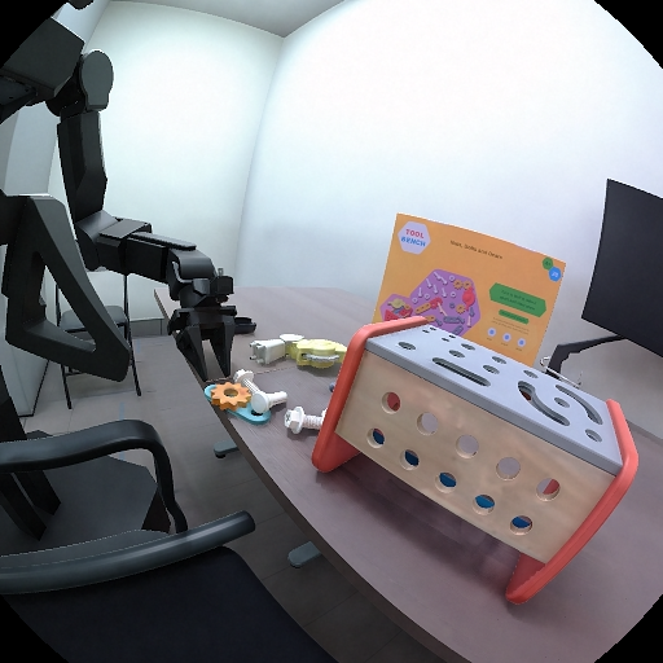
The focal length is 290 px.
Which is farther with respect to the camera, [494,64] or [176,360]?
[176,360]

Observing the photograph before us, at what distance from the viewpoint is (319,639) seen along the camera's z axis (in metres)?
0.478

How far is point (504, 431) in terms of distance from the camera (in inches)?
6.39

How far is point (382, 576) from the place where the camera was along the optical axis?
0.172 m

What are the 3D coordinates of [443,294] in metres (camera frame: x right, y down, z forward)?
(0.239, -0.079, 0.588)

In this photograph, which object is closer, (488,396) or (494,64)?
(488,396)

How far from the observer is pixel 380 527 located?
0.729 ft

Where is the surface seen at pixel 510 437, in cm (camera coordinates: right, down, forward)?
(11.9, 7.0, 15.9)

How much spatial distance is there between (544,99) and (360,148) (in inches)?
32.92

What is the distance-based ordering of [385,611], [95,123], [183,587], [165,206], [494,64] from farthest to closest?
[165,206] > [494,64] > [95,123] > [183,587] > [385,611]

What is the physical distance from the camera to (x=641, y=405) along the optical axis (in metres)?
0.457

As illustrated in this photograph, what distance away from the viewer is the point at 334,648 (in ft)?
1.487

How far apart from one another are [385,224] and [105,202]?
1873 mm

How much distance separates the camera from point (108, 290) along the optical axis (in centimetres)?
169.1

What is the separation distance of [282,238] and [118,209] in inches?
48.96

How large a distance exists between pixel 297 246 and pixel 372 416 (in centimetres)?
147.4

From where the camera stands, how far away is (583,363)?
60.8cm
